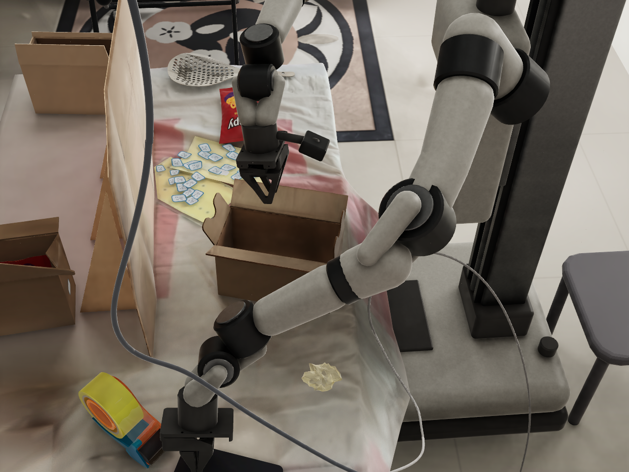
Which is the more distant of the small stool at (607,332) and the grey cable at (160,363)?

small stool

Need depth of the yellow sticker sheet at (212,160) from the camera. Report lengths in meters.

1.70

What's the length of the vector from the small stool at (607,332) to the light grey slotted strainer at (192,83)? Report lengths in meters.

1.11

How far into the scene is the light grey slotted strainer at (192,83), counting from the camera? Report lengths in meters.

1.87

